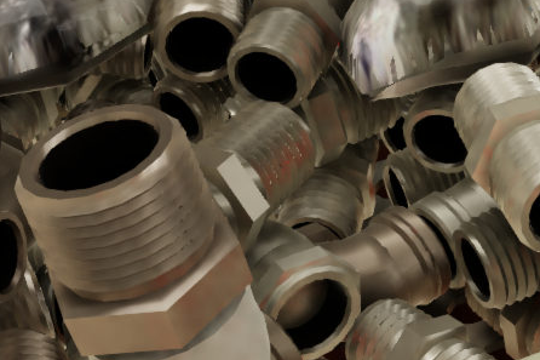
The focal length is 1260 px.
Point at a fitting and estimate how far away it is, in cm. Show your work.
Pixel: (124, 166)
Opposite edges: (60, 312), (231, 228)
Span in pixels = √((231 - 60)² + (312 - 228)²) = 191 px
True span ≈ 2.7 cm
Depth = focal length · true span / span in pixels = 1260 · 2.7 / 191 = 17.8 cm
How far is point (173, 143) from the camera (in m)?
0.174
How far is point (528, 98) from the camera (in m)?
0.230
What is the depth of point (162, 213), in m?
0.172
